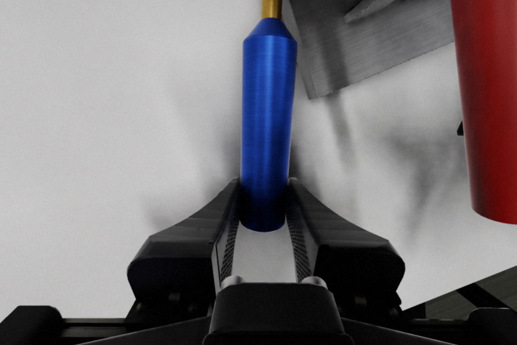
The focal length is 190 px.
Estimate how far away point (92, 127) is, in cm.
10.7
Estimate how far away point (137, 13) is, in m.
0.098
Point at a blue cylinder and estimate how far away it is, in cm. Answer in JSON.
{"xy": [262, 215], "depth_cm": 10.2}
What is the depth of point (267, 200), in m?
0.100
